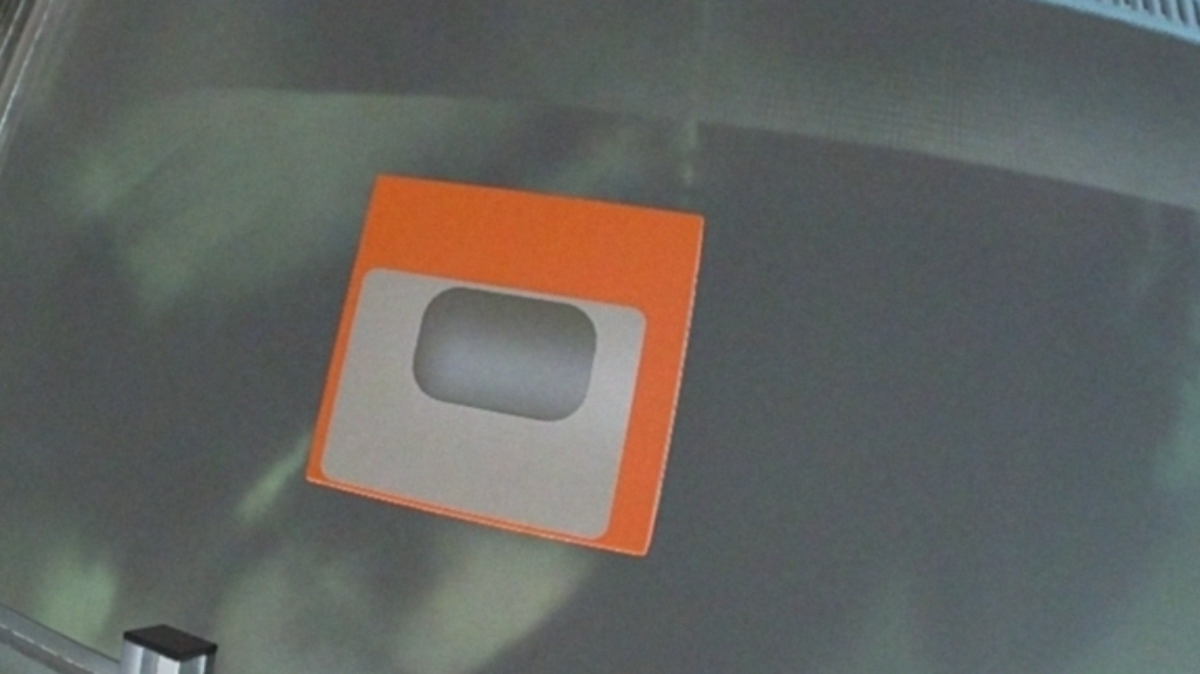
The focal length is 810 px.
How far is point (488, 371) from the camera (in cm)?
25.7
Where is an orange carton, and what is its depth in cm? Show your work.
Location: (517, 371)
Endpoints: (342, 319), (678, 386)
Size in the image = sqrt((678 - 342)^2 + (386 - 319)^2) = 343 px
Real size: about 11.3 cm
Depth = focal length * real size / size in the image = 810 * 11.3 / 343 = 26.7 cm
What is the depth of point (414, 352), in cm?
26.4
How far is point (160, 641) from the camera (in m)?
0.289
